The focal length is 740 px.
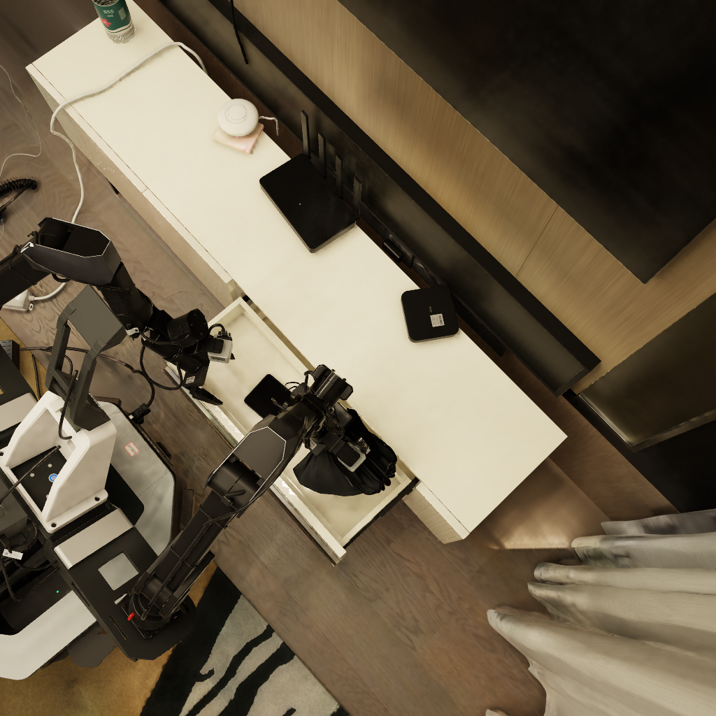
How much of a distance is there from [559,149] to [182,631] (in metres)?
1.069

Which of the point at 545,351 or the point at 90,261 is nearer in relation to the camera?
the point at 90,261

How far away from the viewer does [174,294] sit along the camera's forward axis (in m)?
2.068

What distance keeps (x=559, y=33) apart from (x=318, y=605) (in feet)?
4.763

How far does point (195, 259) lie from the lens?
1.738 meters

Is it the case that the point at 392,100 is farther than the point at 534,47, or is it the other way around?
the point at 392,100

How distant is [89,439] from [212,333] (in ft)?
1.512

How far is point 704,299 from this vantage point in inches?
39.92

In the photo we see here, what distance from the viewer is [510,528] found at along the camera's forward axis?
75.37 inches

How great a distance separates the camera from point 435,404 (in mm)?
1554

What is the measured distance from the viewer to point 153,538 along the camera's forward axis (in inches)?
64.35

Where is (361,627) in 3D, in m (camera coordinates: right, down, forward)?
(0.010, 0.667, 1.839)

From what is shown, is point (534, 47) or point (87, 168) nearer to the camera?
point (534, 47)

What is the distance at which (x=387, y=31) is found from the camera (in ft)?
3.610

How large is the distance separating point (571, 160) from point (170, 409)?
4.374 feet

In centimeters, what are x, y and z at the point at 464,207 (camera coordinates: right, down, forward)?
(19.7, -27.9, 137.6)

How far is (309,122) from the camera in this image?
1.597m
